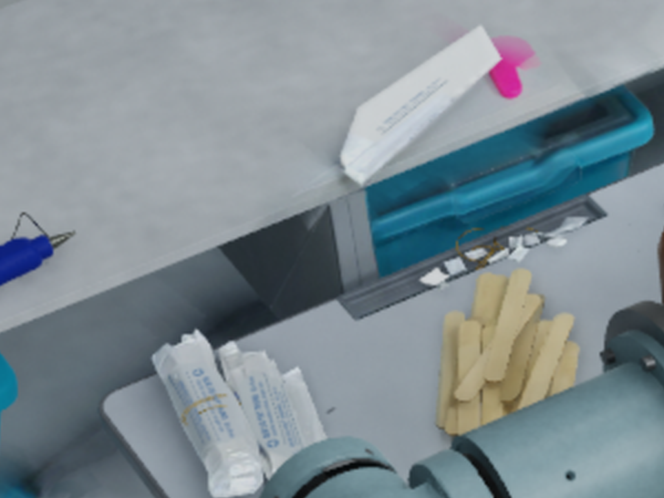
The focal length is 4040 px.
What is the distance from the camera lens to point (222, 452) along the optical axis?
126.34 inches

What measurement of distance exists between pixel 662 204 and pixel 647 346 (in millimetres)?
975

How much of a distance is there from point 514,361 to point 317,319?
18.8 centimetres

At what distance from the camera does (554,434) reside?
2.463m

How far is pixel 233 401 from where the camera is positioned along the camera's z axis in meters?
3.259

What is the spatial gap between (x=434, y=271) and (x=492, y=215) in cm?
16.8

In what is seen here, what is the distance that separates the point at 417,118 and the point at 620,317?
0.886m

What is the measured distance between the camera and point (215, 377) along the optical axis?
328.7cm

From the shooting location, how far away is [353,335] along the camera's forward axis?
3368 millimetres

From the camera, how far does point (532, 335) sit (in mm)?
3323

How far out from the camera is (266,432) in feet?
10.695

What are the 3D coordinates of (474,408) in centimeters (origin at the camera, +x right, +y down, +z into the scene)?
(11.5, 12.8, 325.6)

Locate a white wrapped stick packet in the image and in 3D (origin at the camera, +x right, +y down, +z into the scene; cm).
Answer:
(235,450), at (-7.6, 16.0, 320.9)

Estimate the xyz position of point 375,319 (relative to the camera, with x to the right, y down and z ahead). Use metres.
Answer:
(0.036, 0.059, 3.380)

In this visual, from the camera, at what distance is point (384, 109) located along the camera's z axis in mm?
3415
